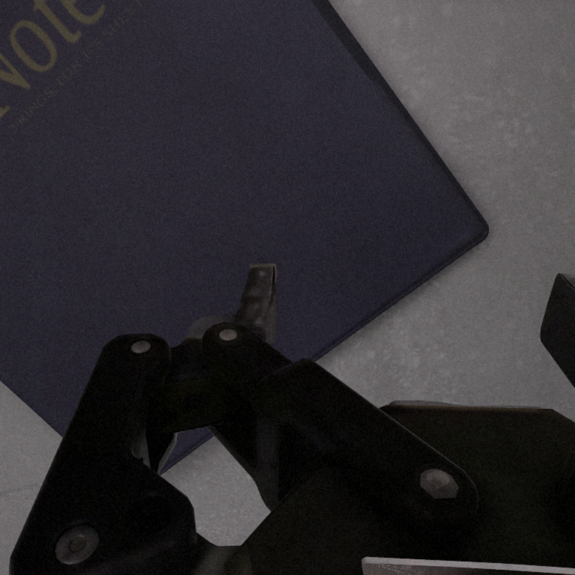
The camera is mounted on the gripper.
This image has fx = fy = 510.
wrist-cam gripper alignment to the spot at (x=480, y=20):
right: 0.043 m / up: 0.077 m
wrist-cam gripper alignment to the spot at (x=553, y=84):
right: 0.079 m / up: 0.051 m
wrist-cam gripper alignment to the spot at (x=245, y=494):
left: 0.071 m / down: 0.211 m
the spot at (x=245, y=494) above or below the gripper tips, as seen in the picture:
below
